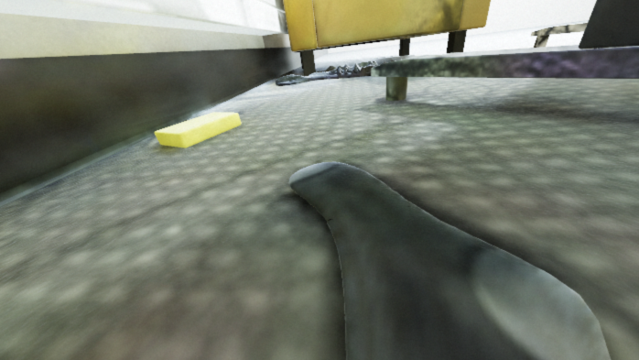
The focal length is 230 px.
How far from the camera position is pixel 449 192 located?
6.61 inches

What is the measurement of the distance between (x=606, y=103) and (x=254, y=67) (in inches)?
37.22

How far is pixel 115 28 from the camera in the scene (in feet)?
1.285

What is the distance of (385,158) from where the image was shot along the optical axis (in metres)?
0.230

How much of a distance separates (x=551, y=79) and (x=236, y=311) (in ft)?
2.122

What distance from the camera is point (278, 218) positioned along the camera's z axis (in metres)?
0.168

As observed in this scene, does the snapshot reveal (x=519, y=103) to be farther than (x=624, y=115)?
Yes

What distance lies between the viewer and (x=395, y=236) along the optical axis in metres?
0.119

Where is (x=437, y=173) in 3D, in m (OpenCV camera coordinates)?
(0.102, -0.005, 0.194)

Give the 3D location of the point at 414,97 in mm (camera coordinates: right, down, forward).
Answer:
(186, -159, 444)

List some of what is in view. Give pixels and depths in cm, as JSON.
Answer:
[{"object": "yellow sponge", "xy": [167, 136], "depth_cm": 34.7}]

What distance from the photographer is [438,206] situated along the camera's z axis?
15.6 centimetres

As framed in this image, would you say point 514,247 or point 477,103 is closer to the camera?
point 514,247

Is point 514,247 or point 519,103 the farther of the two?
point 519,103

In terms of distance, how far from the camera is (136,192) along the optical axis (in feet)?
0.772

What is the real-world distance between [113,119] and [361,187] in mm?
419

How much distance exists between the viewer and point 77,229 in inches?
7.51

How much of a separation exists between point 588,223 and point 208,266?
0.729ft
